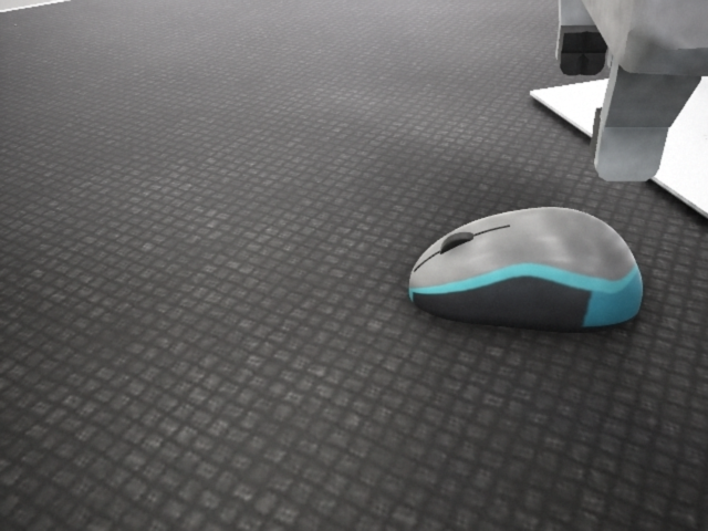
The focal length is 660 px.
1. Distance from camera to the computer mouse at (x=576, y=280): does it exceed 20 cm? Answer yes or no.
Yes
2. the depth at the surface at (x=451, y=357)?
25.8 cm
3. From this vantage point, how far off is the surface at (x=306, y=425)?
23.4 cm
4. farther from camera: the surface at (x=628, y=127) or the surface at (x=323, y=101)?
The surface at (x=323, y=101)
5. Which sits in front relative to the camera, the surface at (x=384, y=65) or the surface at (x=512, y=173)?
The surface at (x=512, y=173)
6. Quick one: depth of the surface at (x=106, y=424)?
23.8 cm
